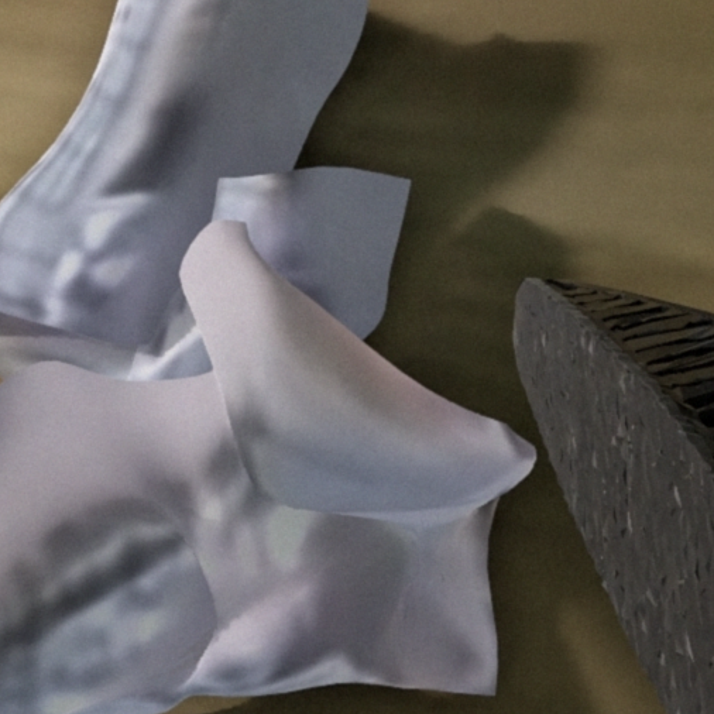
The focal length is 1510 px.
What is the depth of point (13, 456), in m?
0.20
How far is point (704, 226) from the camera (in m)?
0.23
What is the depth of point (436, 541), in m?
0.21
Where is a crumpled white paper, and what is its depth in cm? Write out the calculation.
Location: (319, 576)
Edge pixels: (213, 221), (248, 695)
Apparent span = √((248 − 213)² + (695 − 221)²) = 475 px
Real span ≈ 6.2 cm
Depth = focal length × real span ÷ apparent span = 1510 × 6.2 ÷ 475 = 19.7 cm
